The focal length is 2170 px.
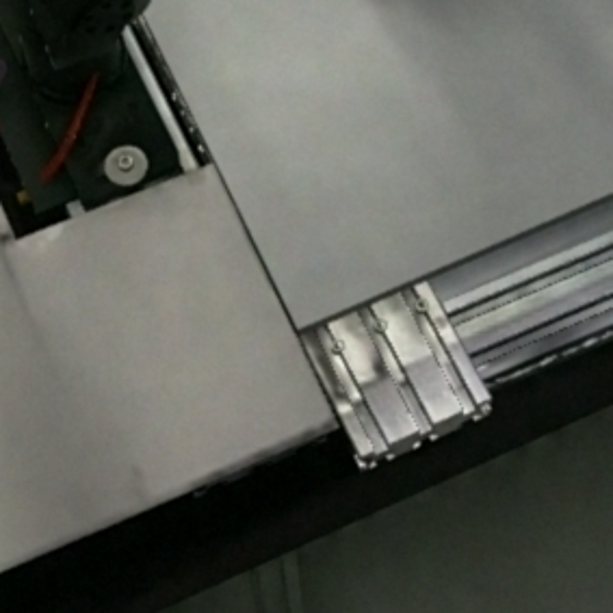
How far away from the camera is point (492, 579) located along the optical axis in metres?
2.07

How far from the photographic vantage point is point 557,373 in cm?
141.4

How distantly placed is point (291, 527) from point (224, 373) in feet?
0.38

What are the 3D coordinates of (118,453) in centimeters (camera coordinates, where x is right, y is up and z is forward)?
(-11.4, -8.9, 131.4)

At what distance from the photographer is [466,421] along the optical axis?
1403 millimetres

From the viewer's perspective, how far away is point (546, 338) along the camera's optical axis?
53.34 inches

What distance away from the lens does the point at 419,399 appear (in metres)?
1.34

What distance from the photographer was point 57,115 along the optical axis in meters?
1.40

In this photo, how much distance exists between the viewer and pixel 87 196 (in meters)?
1.37

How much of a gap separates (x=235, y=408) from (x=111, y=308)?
4.03 inches

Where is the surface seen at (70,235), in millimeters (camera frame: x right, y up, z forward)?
(-150, 45, 1371)

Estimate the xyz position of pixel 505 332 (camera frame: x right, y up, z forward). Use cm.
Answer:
(12.3, -1.6, 135.7)

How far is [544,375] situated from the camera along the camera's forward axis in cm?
141.3

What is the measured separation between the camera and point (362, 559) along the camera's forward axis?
2.08 metres
